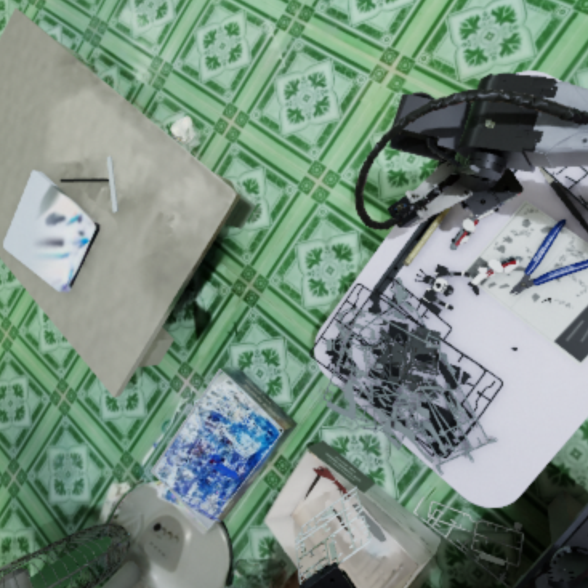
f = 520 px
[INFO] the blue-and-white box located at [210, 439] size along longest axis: 281 millimeters
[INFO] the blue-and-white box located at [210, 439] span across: 190 millimeters
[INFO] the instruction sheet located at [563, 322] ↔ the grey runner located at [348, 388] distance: 336 millimeters
